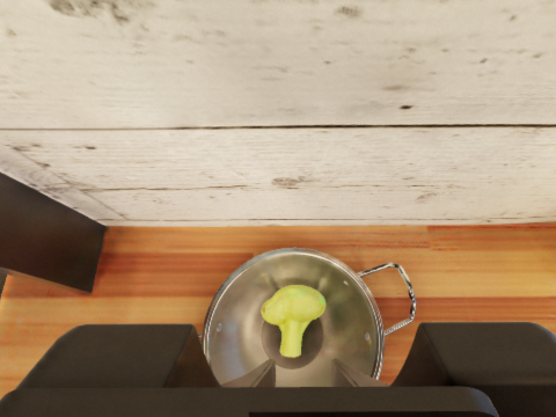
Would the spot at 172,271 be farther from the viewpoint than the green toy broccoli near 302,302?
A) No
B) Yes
B)
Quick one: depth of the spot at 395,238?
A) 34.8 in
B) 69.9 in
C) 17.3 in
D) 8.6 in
D)
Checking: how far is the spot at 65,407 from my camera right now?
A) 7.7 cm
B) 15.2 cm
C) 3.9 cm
C)
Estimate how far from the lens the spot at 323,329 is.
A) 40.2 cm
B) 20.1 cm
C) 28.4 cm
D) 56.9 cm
B)
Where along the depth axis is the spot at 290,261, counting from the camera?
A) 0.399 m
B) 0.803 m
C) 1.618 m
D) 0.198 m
D)
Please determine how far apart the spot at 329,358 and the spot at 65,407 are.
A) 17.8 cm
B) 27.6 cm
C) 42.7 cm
A)
